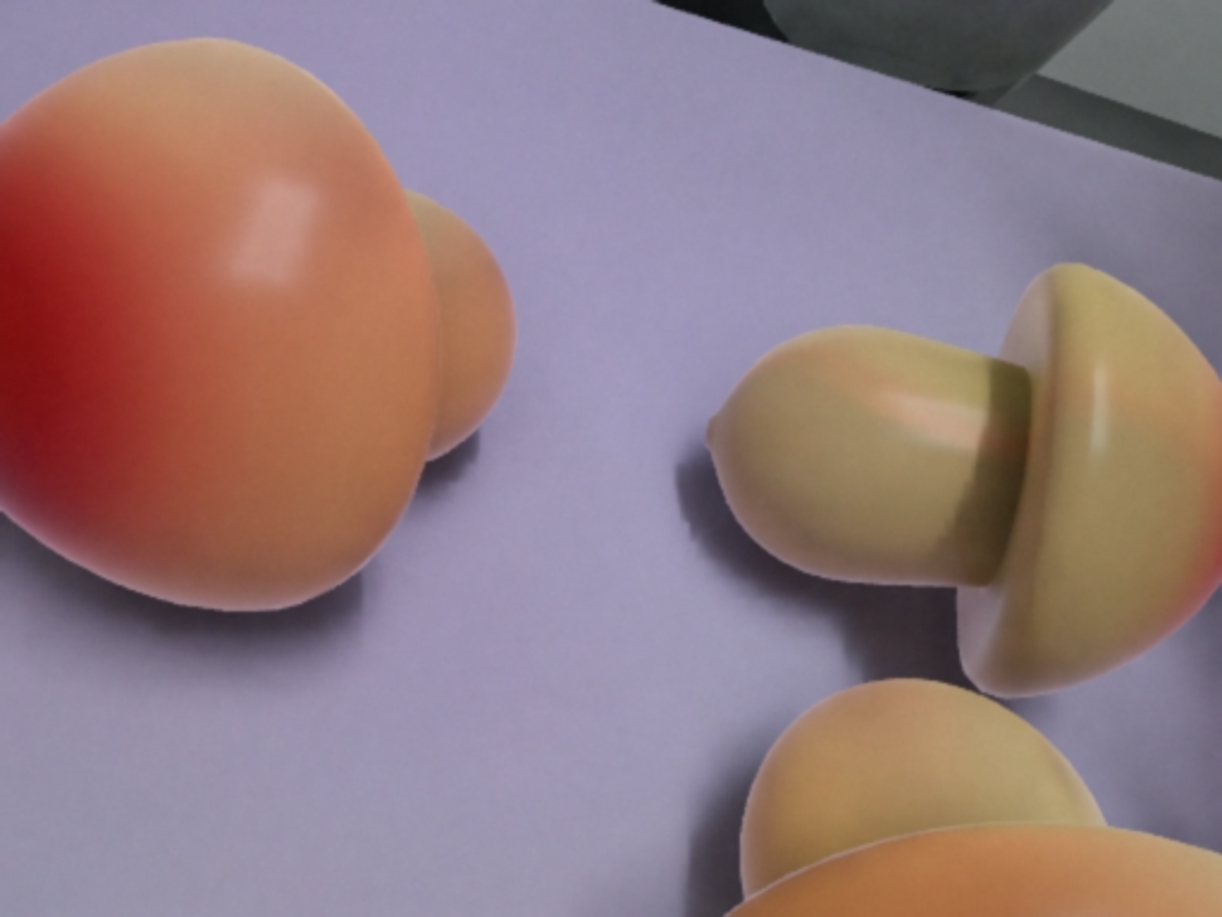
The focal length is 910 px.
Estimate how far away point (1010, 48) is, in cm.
39.7
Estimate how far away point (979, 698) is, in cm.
10.7
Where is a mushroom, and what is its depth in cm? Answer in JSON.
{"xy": [1027, 536], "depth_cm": 11.8}
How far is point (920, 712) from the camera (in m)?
0.10
